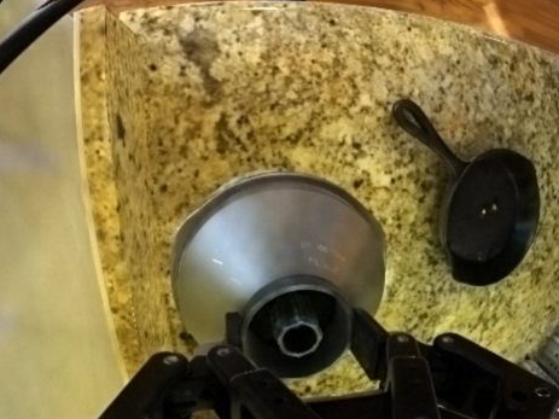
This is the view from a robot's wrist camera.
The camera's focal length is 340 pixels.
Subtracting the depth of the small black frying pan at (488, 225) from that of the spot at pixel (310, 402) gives -10.7 inches.
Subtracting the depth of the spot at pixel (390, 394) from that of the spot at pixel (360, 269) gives 3.5 inches.
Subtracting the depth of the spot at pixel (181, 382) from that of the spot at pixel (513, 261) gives 10.0 inches.
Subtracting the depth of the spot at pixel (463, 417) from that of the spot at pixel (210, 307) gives 3.8 inches.
